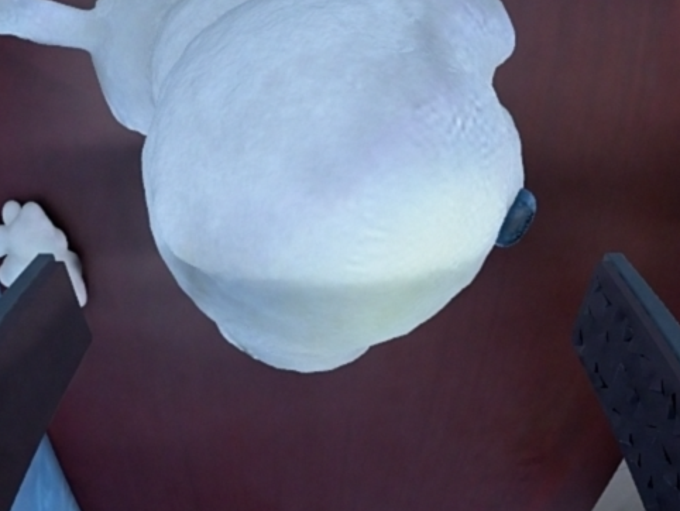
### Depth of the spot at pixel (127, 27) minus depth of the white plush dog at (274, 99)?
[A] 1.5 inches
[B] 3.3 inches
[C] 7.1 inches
B

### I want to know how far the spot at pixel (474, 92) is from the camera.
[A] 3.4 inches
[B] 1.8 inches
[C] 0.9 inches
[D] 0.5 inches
A

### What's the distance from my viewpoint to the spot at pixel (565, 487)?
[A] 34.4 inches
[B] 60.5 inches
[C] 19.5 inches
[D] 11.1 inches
C

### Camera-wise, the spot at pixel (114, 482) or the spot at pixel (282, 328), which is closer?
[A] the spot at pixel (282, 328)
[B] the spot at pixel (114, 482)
A

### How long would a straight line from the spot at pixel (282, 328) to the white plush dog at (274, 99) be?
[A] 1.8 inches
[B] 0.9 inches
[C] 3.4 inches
A

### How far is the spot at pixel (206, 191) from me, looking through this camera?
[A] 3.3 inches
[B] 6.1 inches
A

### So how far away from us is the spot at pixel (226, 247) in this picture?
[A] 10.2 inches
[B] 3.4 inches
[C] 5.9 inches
B

